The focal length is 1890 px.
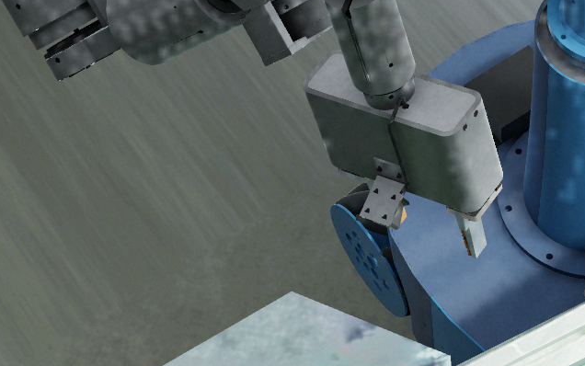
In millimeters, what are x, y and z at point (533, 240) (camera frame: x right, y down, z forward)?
(307, 73, 2409)

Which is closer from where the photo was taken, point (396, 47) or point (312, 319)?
point (396, 47)

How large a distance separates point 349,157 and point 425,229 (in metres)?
1.038

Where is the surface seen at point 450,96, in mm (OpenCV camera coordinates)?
(112, -62, 1340)

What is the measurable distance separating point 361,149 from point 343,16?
148mm

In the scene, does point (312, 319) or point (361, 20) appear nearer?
point (361, 20)

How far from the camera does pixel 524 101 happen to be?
2480mm

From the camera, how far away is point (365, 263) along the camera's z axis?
2.640 meters

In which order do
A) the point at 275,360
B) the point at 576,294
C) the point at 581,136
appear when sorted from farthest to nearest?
the point at 576,294
the point at 581,136
the point at 275,360

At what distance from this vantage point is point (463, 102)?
4.371 feet

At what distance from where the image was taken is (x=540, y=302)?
2.375 m

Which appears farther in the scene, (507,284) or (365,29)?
(507,284)

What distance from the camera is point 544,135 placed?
2241 millimetres

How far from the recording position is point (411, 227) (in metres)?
2.447

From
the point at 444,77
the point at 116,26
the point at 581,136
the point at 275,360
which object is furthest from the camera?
the point at 444,77

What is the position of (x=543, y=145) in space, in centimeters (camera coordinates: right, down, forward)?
(30.0, -4.5, 226.0)

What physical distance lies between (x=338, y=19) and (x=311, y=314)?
0.824 metres

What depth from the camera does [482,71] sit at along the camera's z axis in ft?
8.393

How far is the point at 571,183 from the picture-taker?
2274 mm

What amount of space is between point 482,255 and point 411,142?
1.088 meters

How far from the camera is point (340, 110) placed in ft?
4.506

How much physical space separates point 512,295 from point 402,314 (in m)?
0.256

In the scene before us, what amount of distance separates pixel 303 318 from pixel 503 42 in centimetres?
67.3
